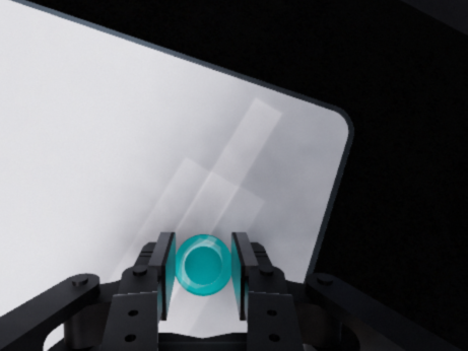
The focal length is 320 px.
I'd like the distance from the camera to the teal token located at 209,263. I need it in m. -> 0.152 meters
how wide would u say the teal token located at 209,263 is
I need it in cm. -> 2.7 centimeters
